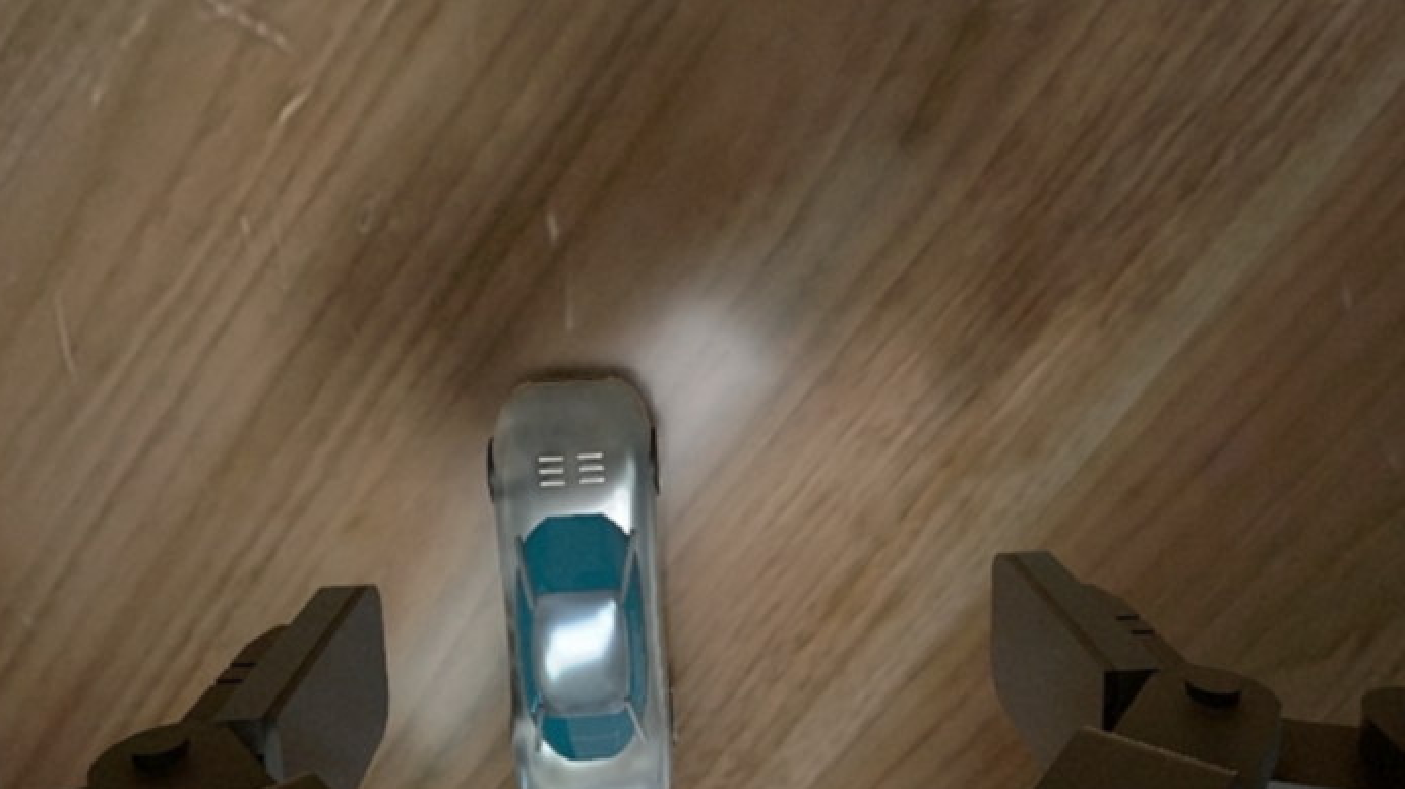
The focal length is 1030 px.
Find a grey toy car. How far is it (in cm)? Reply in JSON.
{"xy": [556, 448], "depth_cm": 19.5}
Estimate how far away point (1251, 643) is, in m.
0.223
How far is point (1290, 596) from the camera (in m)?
0.222
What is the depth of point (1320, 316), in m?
0.212
